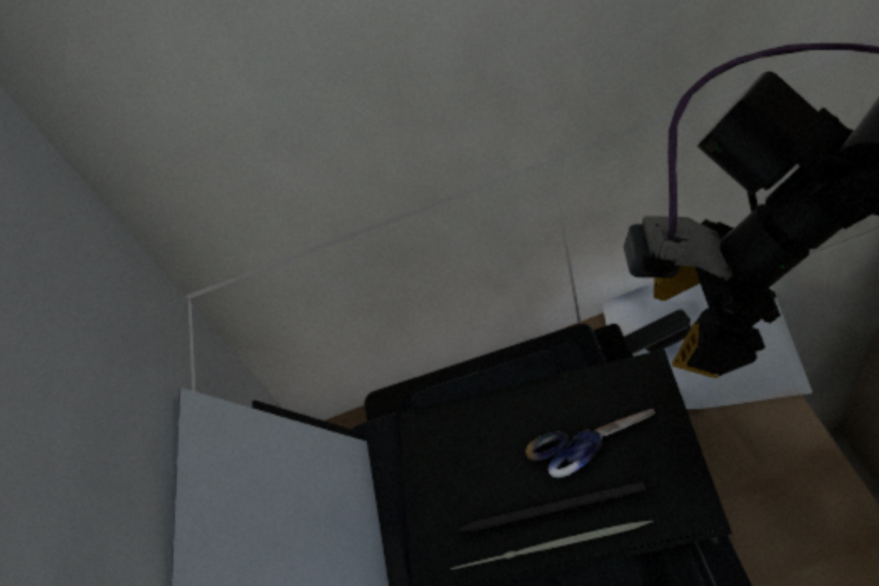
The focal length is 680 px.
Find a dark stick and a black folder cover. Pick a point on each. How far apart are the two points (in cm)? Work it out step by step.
Dark stick: pixel (532, 513), depth ≈ 64.5 cm
Black folder cover: pixel (464, 449), depth ≈ 70.8 cm
Offset in the image plane ≈ 8.6 cm
Depth offset = 70.8 - 64.5 = 6.3 cm
Total distance = sqrt(offset in the image plane^2 + depth offset^2) = sqrt(8.6^2 + 6.3^2) = 10.7 cm
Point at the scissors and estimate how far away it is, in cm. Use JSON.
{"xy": [582, 446], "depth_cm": 67.3}
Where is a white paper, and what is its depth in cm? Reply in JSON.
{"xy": [241, 513], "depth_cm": 57.4}
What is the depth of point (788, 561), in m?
0.721
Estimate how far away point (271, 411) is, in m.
0.671
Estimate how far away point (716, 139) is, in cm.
50.7
